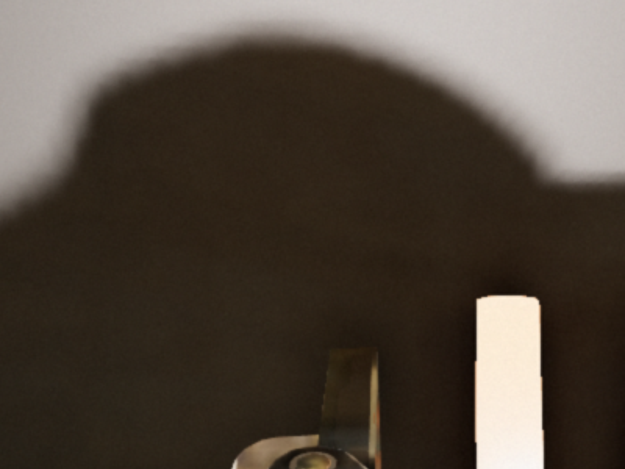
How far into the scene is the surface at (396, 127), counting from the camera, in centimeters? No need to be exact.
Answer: Looks like 18 centimeters.
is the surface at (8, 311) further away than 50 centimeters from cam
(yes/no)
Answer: no
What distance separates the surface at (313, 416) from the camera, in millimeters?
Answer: The depth is 193 millimeters.
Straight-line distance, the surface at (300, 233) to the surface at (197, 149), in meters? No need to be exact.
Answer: Best guess: 0.03 meters.
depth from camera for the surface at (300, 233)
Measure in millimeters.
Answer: 188 millimeters.
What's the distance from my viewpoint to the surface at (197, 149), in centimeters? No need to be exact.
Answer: The depth is 19 centimeters.
